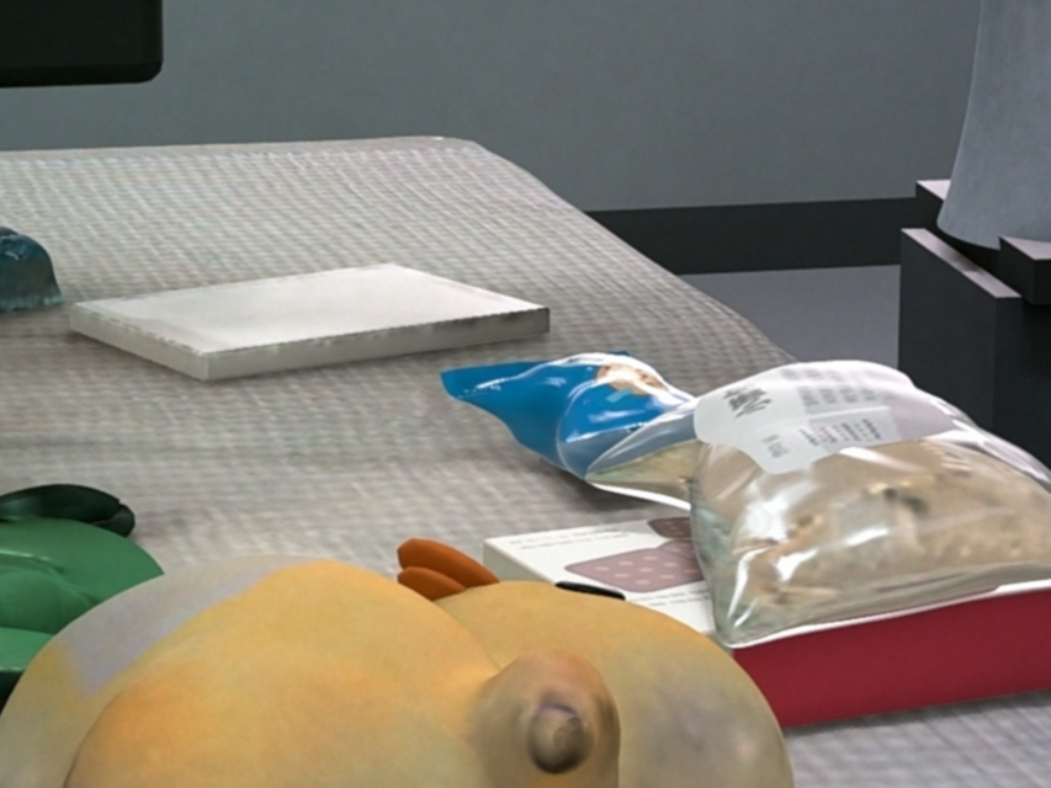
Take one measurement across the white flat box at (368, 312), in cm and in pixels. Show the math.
Actual size ≈ 14.8 cm
Opposite edges: (113, 345), (507, 295)
Apparent size = √((507 − 113)² + (345 − 295)²) = 397 px
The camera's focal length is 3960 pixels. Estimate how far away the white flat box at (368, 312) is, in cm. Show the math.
Depth = focal length × actual size ÷ apparent size = 3960 × 14.8 ÷ 397 = 147.6 cm
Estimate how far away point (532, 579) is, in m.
1.017
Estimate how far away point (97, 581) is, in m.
1.059
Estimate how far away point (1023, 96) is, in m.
1.526
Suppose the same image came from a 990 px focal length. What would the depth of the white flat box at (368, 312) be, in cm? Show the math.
Depth = focal length × actual size ÷ apparent size = 990 × 14.8 ÷ 397 = 36.9 cm
